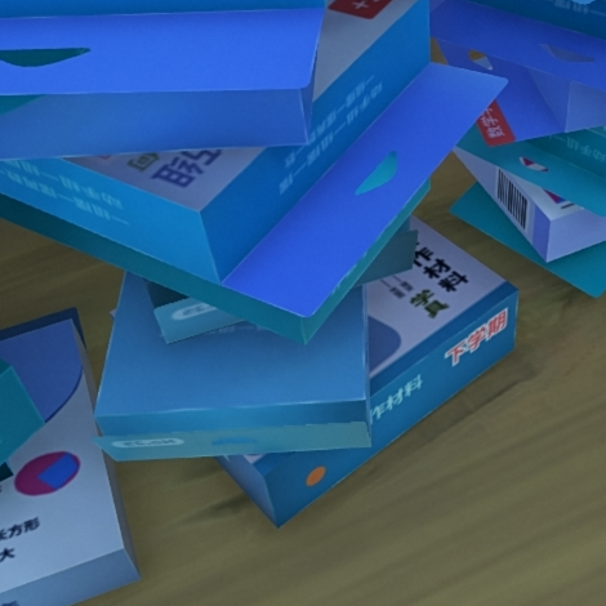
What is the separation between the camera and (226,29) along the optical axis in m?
0.19

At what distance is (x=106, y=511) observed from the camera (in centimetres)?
30.9

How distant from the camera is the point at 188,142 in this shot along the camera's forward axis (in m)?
0.24

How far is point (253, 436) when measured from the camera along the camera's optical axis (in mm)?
285

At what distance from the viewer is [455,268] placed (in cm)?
34.8

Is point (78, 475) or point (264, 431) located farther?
point (78, 475)

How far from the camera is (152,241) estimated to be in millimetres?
252

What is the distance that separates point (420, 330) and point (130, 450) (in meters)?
0.11

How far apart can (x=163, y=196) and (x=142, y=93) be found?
0.03 metres

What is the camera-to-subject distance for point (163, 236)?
247mm

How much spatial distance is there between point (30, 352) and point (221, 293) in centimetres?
12.9

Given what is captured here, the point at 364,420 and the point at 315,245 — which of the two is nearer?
the point at 315,245

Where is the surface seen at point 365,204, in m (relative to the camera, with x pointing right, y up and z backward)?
(0.018, 0.028, -0.260)

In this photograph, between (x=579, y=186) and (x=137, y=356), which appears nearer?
(x=137, y=356)

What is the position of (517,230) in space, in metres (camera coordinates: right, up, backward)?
(0.089, 0.030, -0.385)

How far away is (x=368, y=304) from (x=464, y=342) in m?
0.04

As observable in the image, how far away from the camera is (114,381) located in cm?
29.7
